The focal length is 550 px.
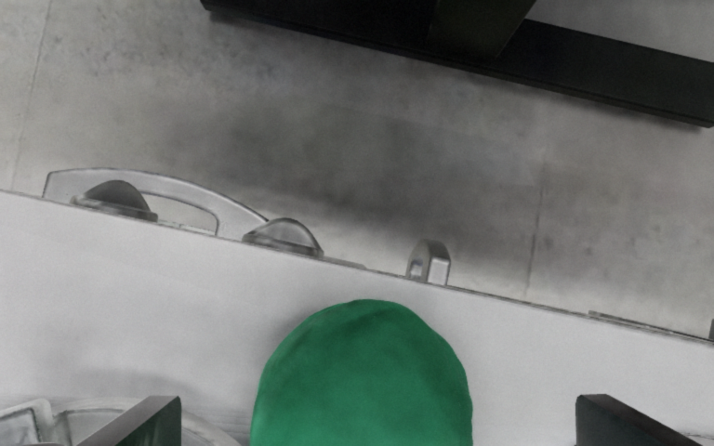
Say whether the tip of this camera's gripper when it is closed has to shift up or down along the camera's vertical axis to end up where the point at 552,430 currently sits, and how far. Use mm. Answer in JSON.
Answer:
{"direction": "down", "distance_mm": 23}

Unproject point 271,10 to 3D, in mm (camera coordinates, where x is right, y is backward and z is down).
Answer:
(-95, -619, -238)

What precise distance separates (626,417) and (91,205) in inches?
8.01

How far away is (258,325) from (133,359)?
4.4 cm

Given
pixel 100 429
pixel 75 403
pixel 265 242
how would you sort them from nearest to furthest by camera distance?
pixel 100 429, pixel 75 403, pixel 265 242

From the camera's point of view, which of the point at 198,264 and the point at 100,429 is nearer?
the point at 100,429

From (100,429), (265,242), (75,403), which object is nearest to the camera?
(100,429)

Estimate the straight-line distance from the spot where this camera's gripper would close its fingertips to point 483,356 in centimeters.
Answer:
7.1

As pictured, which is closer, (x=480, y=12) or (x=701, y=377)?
(x=701, y=377)

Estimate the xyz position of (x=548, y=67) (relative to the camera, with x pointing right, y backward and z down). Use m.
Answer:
(0.214, -0.618, -0.174)

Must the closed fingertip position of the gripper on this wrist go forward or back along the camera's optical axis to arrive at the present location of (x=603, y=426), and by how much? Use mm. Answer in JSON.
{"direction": "back", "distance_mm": 25}

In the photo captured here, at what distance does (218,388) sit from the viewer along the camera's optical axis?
18.8cm

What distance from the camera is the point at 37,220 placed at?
0.626ft

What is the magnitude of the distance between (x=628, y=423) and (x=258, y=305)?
124 millimetres

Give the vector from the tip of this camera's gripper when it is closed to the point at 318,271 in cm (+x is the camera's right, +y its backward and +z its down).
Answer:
(-1.7, -6.0, -3.1)

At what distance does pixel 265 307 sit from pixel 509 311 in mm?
84

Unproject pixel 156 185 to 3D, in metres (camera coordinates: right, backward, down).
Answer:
(-0.111, -0.306, -0.021)

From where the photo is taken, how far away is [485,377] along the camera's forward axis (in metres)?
0.189

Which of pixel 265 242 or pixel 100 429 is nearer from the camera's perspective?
pixel 100 429

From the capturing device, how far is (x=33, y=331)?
189mm

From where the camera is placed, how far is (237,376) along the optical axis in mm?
188

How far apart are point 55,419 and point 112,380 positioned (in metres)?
0.022

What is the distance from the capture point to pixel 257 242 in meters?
0.224

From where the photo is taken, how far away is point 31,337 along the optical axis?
18.9 cm

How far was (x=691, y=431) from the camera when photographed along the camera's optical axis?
18.8cm

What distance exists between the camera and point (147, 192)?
1.004ft
